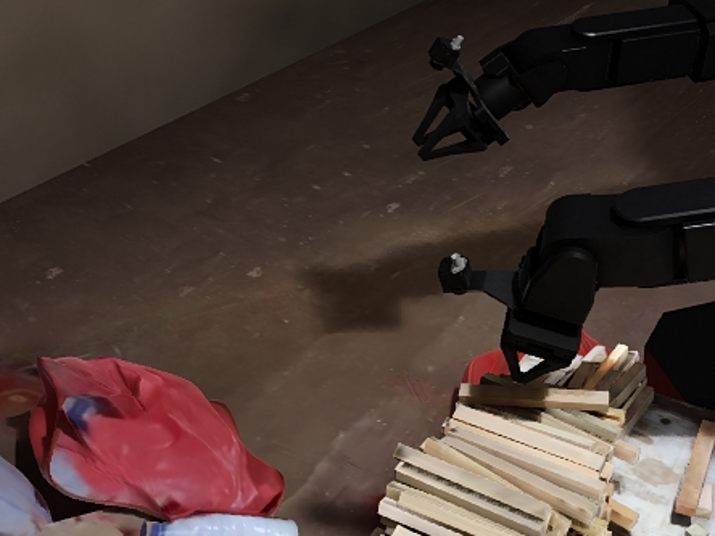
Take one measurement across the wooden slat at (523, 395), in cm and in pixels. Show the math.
Actual size ~ 15.1 cm
Edges: (459, 392), (608, 401)
Apparent size = sqrt((608 - 459)**2 + (401 - 392)**2) = 149 px
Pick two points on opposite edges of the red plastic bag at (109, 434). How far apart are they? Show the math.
Actual size ~ 37.9 cm
Edges: (29, 424), (254, 454)
Apparent size = sqrt((254 - 29)**2 + (454 - 424)**2) = 227 px
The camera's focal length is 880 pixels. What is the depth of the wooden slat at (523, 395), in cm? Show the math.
Depth = focal length * actual size / apparent size = 880 * 15.1 / 149 = 89.2 cm
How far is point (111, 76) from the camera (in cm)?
251.9
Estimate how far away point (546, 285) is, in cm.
74.9
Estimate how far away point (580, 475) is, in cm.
79.4
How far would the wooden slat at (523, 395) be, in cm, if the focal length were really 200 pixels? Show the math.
Depth = focal length * actual size / apparent size = 200 * 15.1 / 149 = 20.3 cm
